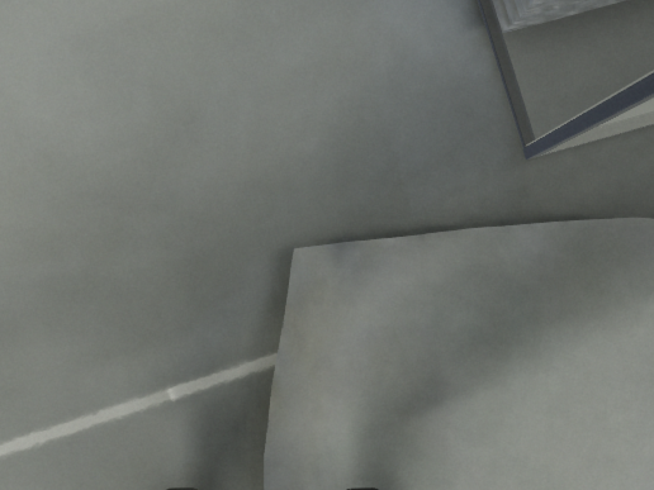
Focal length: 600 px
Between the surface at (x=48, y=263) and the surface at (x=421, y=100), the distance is 0.094 meters.
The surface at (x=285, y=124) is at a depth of 0.137 meters.
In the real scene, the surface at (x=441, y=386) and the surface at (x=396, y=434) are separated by 0.015 meters, point to point.
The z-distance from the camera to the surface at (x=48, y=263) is 0.135 meters.
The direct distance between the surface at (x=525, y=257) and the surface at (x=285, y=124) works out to 0.062 meters.
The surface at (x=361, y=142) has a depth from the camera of 0.138 meters.
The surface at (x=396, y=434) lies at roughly 0.134 meters from the camera.
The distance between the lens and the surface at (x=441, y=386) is 0.135 meters.
